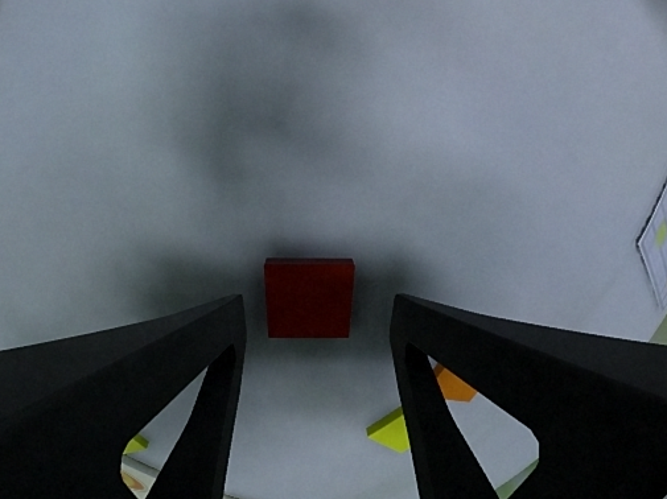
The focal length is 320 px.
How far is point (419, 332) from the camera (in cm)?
6.2
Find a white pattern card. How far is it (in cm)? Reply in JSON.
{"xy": [663, 255], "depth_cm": 9.4}
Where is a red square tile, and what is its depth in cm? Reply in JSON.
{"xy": [311, 308], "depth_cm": 9.3}
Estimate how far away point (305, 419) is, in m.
0.12
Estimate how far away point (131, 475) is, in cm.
13.7
